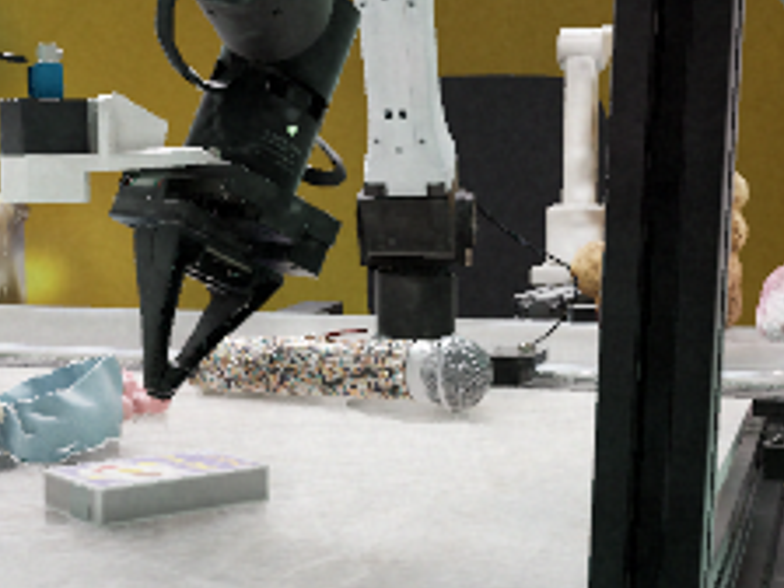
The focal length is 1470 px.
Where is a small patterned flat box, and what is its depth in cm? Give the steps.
Location: (162, 477)
Edge pixels: (45, 502), (268, 473)
Span in pixels = sqrt((268 - 45)^2 + (502 - 473)^2) = 225 px
True span: about 10.2 cm
Distance = focal length * true span / span in pixels = 1470 * 10.2 / 225 = 66.6 cm
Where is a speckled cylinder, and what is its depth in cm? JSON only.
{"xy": [463, 379], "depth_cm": 94.6}
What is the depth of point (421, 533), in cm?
63.3
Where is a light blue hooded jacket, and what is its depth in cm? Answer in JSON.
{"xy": [26, 414], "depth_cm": 78.9}
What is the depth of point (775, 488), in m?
0.976
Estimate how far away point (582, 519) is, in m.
0.661
